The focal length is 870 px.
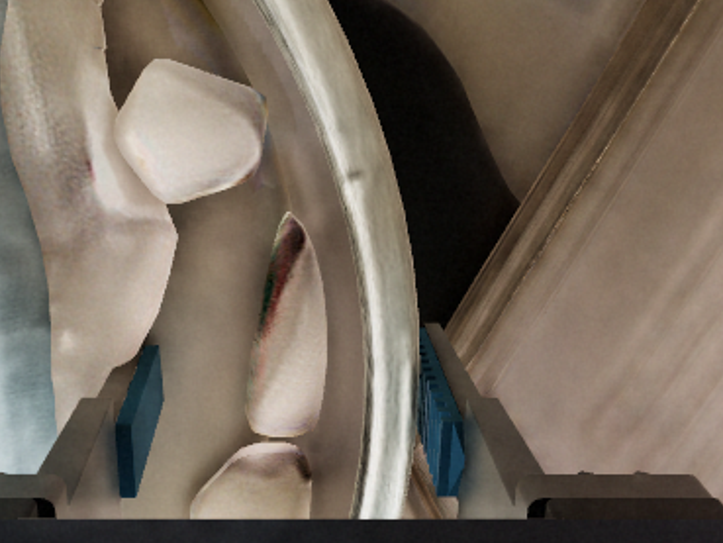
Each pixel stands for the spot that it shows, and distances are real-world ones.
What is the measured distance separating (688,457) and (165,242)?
0.153 m

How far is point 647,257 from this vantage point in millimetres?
293

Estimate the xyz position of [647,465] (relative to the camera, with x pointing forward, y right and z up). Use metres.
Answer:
(0.252, 0.080, -0.055)

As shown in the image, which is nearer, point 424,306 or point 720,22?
point 720,22

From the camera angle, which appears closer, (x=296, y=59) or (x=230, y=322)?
(x=296, y=59)

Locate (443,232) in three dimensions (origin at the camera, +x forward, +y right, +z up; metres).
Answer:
(0.412, 0.038, 0.018)

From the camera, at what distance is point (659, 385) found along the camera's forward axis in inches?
10.41

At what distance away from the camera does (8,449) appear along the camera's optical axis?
6.71 inches

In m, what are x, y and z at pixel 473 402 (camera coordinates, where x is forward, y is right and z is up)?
(0.157, 0.020, -0.023)

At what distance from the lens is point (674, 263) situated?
11.00 inches

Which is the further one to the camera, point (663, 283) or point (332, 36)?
point (663, 283)

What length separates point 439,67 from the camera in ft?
1.334

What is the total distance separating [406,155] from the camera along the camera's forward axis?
0.397 meters

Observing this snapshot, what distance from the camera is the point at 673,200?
0.967 feet

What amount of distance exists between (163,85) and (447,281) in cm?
27.1

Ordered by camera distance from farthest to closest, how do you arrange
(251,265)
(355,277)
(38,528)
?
(251,265) → (355,277) → (38,528)

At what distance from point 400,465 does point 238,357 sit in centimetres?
4.7

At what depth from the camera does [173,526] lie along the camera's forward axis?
104 mm

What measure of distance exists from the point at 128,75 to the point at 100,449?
0.258 ft

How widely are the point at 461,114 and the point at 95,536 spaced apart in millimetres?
336

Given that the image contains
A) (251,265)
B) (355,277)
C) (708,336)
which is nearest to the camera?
(355,277)

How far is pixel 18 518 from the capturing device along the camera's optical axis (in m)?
0.108

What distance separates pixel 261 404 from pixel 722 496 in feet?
0.386
